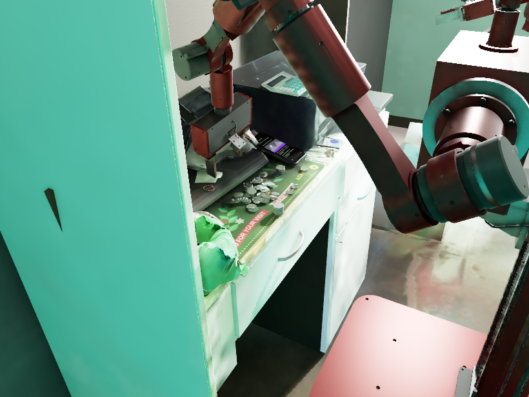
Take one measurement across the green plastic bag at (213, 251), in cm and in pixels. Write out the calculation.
Physical size ≈ 13.6 cm
Edges: (198, 217), (227, 281)
Size in pixels = √((227 - 198)² + (281 - 217)²) = 70 px
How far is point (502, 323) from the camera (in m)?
1.018
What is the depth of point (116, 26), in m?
0.534
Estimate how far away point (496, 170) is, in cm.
49.4
